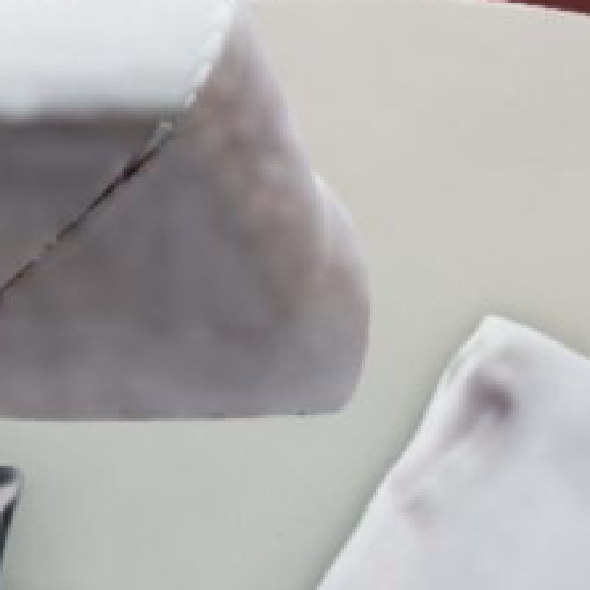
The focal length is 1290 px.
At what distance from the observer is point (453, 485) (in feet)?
1.404

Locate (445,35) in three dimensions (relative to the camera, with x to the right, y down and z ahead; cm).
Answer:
(5.9, -10.3, 53.0)

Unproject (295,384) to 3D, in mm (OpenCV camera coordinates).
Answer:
(0, 20, 285)

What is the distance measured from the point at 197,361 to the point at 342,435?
20.4 cm

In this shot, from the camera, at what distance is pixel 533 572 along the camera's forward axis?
0.415 m

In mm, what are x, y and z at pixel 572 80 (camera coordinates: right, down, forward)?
(107, -82, 517)

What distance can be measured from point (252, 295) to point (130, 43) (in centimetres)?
5.0

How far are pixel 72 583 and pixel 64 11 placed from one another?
27.6 centimetres

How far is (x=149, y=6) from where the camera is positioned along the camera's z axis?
7.93 inches

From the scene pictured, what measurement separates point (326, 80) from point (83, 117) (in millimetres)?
337

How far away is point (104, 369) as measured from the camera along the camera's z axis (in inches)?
10.52

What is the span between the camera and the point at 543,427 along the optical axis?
0.436 meters

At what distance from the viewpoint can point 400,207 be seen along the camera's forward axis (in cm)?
49.6

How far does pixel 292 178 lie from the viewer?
0.726ft

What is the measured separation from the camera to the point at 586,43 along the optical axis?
1.722 feet

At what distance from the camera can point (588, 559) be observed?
1.367ft
